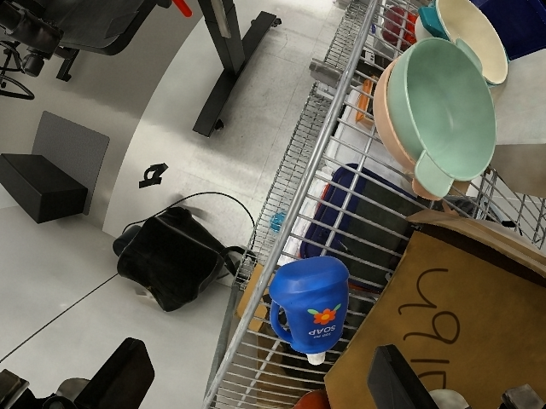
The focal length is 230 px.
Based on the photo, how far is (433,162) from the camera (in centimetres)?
13.2

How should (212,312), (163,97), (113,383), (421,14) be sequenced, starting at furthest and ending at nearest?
(163,97) → (212,312) → (421,14) → (113,383)

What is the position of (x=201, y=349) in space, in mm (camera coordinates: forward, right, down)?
(551, -202, 413)

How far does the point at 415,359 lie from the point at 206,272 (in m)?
0.658

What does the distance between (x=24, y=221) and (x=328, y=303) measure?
1.212 metres

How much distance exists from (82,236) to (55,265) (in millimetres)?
288

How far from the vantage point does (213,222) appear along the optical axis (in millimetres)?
951

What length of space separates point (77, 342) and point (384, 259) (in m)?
0.862

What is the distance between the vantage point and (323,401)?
218mm

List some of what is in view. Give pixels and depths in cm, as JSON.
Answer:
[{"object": "green bowl", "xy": [443, 149], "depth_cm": 18.2}, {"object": "peach bowl", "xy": [402, 158], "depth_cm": 16.7}, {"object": "blue soap bottle", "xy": [312, 312], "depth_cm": 17.9}]

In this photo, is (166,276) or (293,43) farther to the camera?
(293,43)

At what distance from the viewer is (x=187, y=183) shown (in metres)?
0.928

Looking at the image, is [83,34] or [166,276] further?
[166,276]

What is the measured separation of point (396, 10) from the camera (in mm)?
502

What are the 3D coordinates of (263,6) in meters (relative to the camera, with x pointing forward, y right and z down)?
(0.834, -0.047, -0.953)

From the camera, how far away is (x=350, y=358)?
21.5 cm

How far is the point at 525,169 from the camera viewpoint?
16.1 centimetres

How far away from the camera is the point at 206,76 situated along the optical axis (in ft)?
2.867
